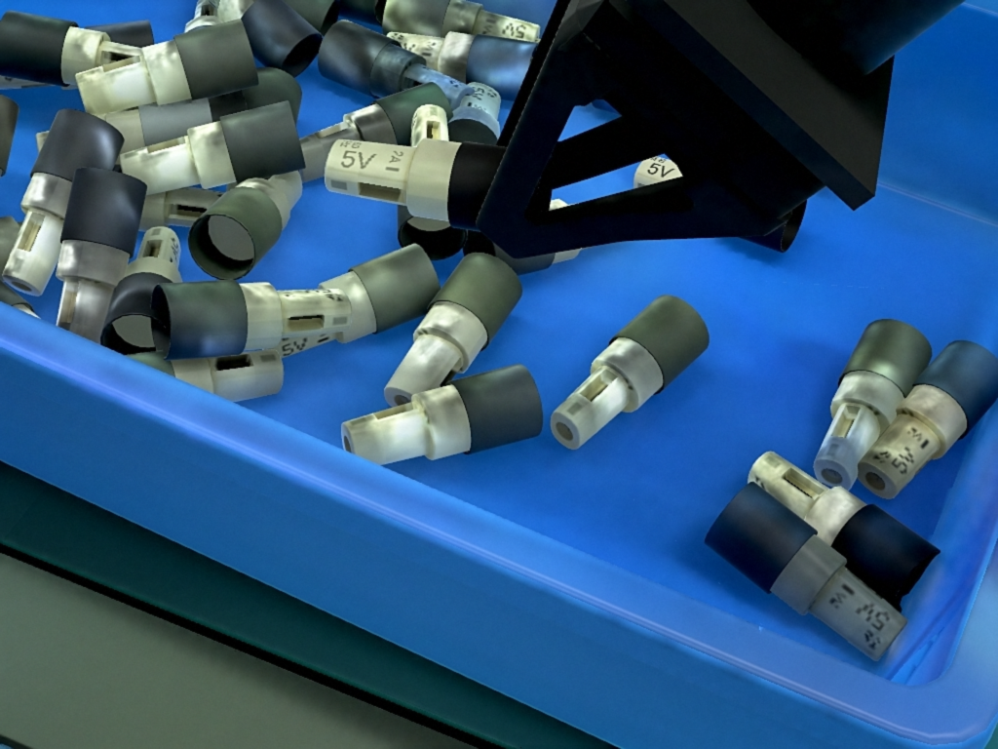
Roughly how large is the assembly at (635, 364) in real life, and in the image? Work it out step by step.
Actual size ≈ 5.9 cm
Opposite edges: (556, 438), (695, 310)
Apparent size = √((695 - 556)² + (438 - 310)²) = 189 px
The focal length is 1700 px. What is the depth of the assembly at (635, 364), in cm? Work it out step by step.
Depth = focal length × actual size / apparent size = 1700 × 5.9 / 189 = 53.1 cm
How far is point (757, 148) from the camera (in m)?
0.36
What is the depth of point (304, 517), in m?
0.42
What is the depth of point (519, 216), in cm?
41.6
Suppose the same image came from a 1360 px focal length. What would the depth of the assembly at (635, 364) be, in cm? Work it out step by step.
Depth = focal length × actual size / apparent size = 1360 × 5.9 / 189 = 42.5 cm
